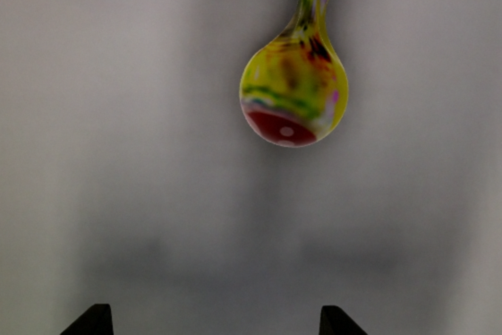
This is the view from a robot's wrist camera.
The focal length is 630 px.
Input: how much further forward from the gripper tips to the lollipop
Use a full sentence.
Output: Along the tool axis, the lollipop sits beyond the tool tip by 44 millimetres.
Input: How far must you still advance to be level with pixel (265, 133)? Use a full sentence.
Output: The axial distance from the jaws to pixel (265, 133) is 45 millimetres.
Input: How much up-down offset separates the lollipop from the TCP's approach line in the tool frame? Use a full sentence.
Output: In the wrist view, the vertical jog that puts the tool tip in line with the lollipop is 34 millimetres up.
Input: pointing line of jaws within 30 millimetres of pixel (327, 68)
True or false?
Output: False
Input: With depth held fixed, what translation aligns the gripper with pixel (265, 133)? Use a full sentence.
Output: The lateral and vertical move bringing the gripper in line with pixel (265, 133) is 11 millimetres to the right and 19 millimetres up.
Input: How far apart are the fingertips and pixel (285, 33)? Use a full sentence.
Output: From the fingertips, the distance to pixel (285, 33) comes to 70 millimetres.
